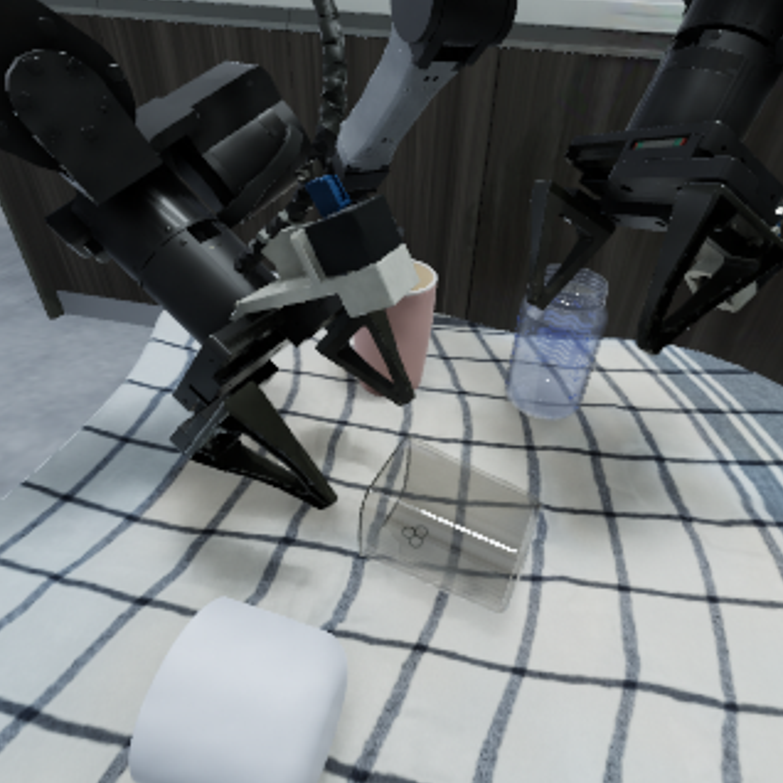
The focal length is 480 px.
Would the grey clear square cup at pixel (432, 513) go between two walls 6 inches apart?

Yep.

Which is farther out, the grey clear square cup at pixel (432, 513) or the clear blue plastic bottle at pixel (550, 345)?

The clear blue plastic bottle.

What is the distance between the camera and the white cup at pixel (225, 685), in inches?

7.1 inches.

